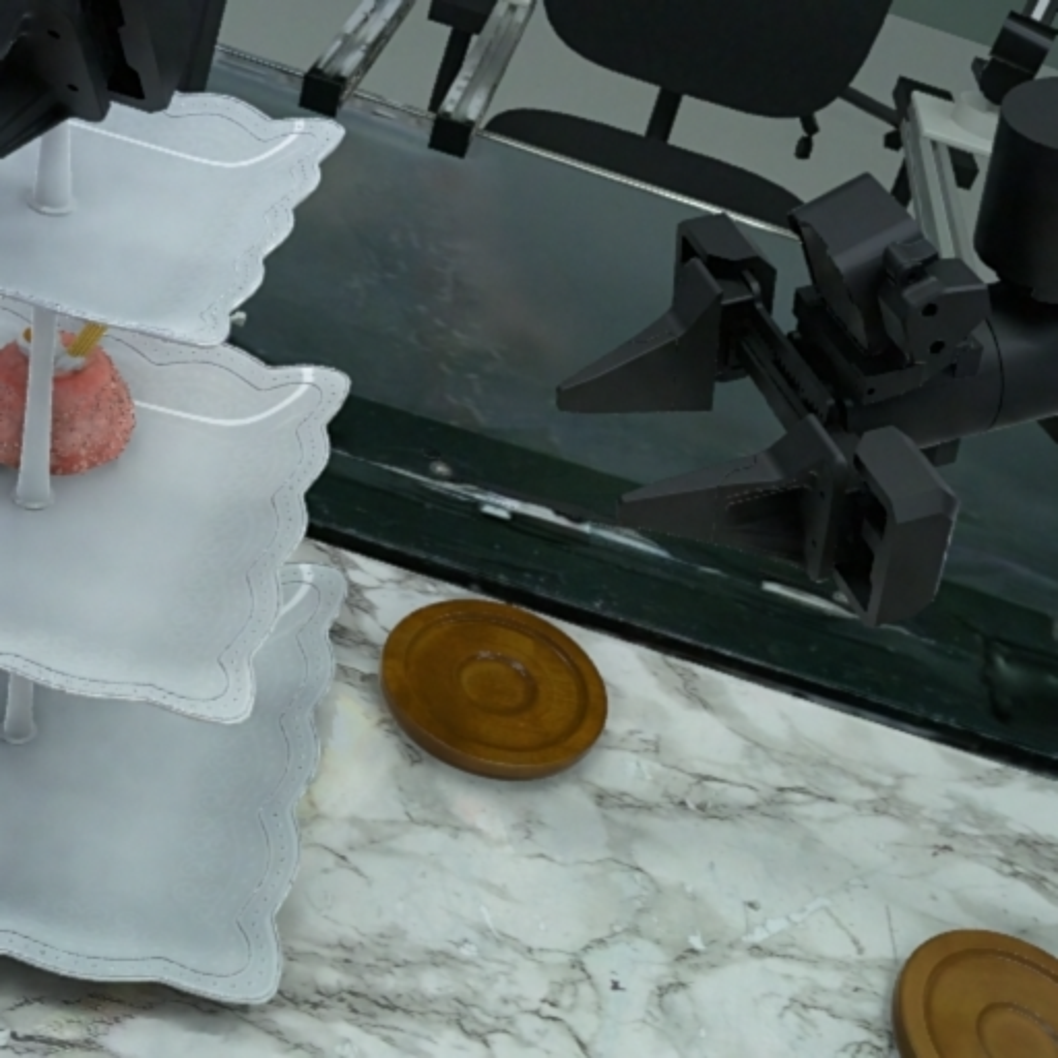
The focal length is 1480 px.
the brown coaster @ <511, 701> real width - 11 centimeters
